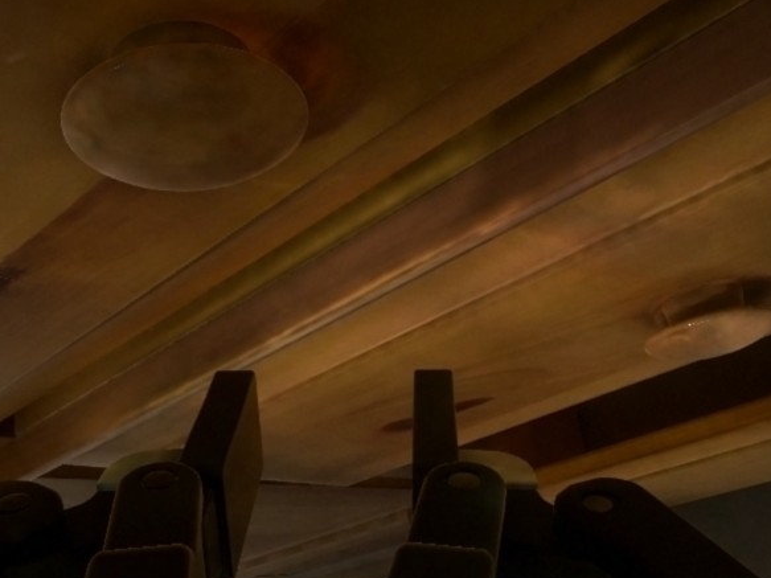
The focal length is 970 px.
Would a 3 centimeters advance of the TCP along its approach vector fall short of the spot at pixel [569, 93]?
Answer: yes
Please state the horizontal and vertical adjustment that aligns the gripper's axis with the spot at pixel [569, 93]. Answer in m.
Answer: right: 0.054 meters, up: 0.048 meters
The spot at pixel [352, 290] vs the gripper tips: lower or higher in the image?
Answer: higher
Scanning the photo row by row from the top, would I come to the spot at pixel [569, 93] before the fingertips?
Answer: yes
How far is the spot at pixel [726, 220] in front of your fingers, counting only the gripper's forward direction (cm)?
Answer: approximately 10.5 centimeters
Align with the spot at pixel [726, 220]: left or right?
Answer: right
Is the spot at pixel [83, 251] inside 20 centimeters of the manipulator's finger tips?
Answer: yes
